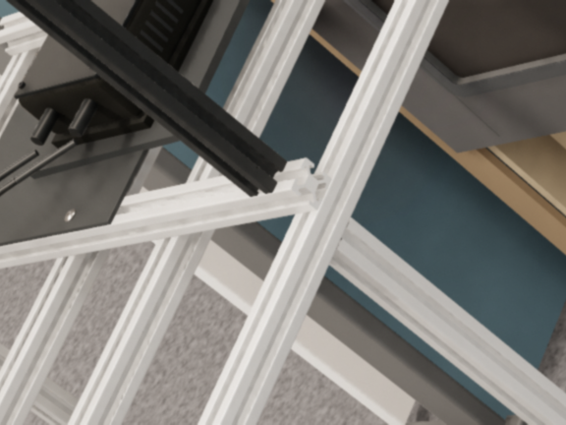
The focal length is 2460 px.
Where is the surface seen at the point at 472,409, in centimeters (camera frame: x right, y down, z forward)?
(15.8, 16.4, 205.7)

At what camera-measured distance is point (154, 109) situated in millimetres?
1241

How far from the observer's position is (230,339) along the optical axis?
8.333 ft

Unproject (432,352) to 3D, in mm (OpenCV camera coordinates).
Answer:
(124, 116, 2040)

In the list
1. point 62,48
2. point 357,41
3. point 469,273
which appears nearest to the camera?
point 62,48

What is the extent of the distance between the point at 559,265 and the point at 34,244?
31.12 inches

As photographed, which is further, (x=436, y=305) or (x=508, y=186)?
(x=508, y=186)

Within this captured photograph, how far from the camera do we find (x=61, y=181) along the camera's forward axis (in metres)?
1.459

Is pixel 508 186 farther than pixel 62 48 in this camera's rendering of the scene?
Yes

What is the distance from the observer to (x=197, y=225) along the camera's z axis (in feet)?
4.387

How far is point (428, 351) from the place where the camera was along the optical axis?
2.038 metres

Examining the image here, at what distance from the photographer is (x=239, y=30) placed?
6.414ft

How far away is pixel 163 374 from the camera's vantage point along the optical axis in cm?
260.1

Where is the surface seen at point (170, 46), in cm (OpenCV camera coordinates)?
(-6.5, -9.5, 141.9)

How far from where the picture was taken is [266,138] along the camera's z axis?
196.0cm

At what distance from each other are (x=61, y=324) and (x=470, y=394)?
0.692 metres

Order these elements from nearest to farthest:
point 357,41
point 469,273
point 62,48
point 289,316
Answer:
point 289,316
point 62,48
point 357,41
point 469,273

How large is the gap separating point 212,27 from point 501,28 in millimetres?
447

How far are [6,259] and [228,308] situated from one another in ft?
3.599

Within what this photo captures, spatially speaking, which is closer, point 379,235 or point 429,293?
point 429,293

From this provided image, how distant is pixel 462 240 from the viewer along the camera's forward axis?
2.075 metres

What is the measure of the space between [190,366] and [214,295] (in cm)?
9.2

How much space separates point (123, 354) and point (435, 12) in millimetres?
250
